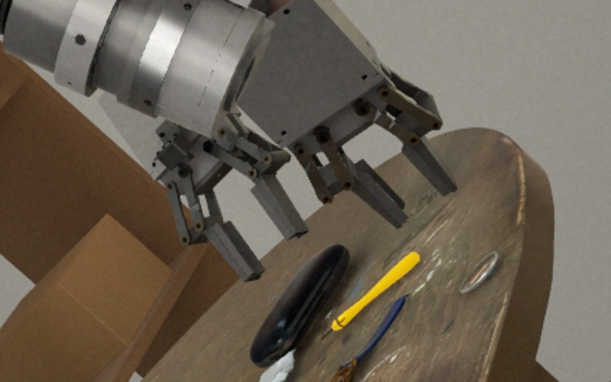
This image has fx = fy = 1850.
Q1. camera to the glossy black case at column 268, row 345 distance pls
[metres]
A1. 1.54

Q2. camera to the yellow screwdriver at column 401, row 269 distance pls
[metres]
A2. 1.43

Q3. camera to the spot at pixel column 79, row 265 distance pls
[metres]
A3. 2.95

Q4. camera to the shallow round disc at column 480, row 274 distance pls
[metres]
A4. 1.24

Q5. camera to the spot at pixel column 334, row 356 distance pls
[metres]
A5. 1.43

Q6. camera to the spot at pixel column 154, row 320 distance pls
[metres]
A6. 2.94

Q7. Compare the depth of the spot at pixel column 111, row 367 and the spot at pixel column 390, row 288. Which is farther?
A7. spot at pixel column 111, row 367

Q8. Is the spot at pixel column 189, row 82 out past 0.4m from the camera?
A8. yes

